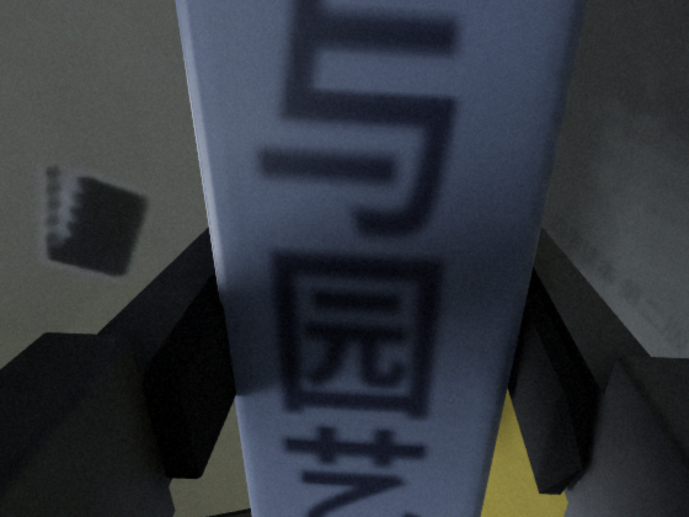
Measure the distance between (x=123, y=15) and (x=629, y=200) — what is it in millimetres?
221

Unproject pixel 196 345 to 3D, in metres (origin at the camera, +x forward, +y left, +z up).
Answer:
(0.045, 0.013, -0.008)

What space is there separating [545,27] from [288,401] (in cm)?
4.5

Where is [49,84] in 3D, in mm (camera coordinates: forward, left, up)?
(232, 127, 75)

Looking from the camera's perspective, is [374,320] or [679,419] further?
[374,320]

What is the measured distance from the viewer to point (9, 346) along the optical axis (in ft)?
0.86

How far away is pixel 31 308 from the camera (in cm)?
25.8

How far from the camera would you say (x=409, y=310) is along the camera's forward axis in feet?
0.16

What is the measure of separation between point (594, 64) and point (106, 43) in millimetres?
203

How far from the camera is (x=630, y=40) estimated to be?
150 millimetres

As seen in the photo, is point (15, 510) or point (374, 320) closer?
point (15, 510)

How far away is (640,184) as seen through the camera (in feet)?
0.48

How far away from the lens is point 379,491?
61 mm

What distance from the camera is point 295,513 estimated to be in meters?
0.07

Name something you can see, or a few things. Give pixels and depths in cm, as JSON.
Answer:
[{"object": "lilac grey book", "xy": [368, 186], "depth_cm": 4.4}]

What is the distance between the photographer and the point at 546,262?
0.06m

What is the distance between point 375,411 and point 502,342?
17 millimetres
